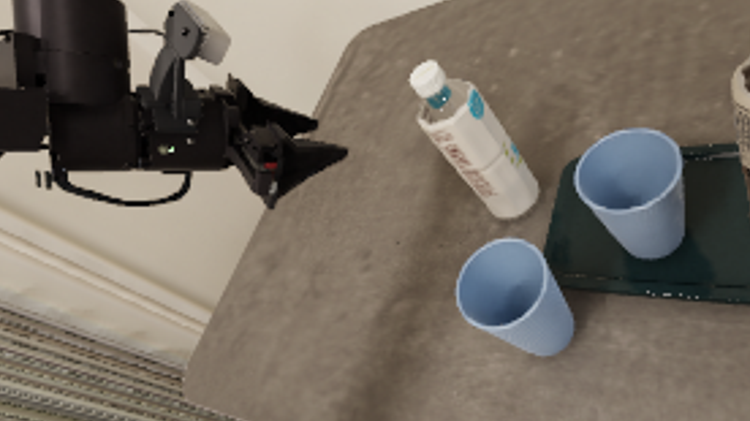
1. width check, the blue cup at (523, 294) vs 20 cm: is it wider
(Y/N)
N
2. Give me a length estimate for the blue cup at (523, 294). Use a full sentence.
The span of the blue cup at (523, 294) along its longest direction is 11.1 cm.
